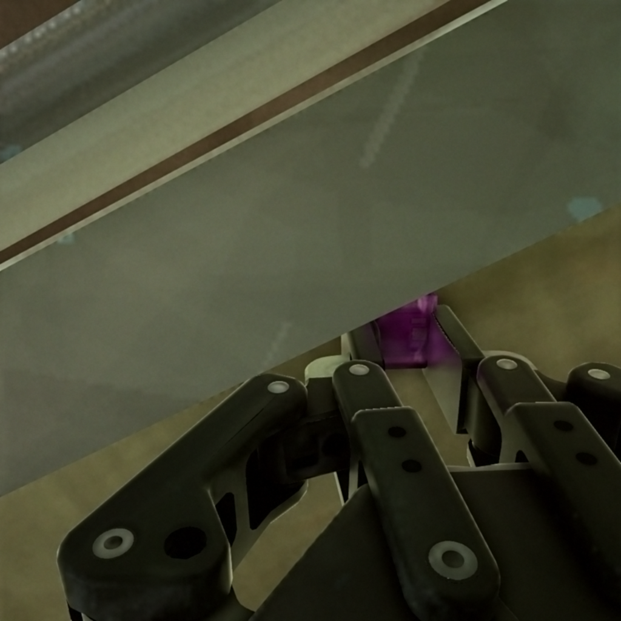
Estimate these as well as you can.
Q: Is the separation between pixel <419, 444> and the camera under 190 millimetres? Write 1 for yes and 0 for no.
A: 1
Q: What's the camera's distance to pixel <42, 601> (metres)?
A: around 0.216 metres
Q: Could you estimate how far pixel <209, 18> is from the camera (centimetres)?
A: around 3.2 centimetres
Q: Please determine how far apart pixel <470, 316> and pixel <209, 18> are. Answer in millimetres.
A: around 163 millimetres
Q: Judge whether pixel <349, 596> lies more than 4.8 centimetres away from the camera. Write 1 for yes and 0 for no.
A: 1
